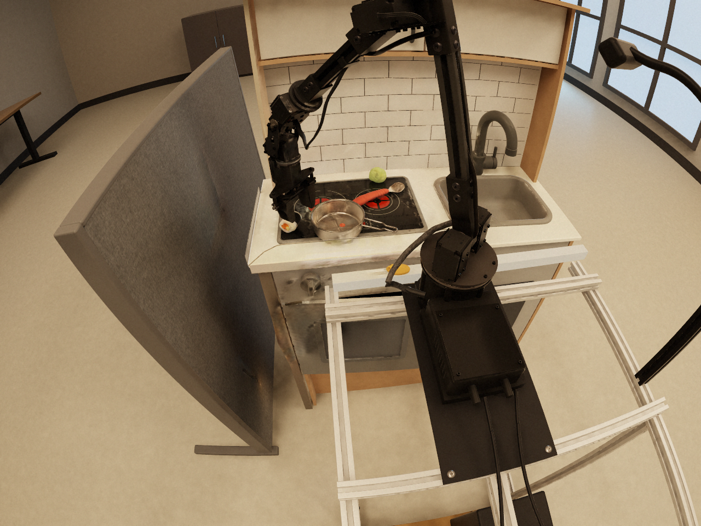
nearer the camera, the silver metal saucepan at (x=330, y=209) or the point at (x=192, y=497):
The silver metal saucepan at (x=330, y=209)
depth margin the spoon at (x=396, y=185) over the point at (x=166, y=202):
0.16 meters
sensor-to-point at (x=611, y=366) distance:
1.11 meters
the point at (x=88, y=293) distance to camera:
1.47 meters
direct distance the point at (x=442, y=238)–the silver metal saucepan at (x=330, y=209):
0.34 meters
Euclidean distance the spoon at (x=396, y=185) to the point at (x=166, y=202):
0.47 meters
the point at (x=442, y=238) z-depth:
0.38 meters
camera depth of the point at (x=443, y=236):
0.39 meters
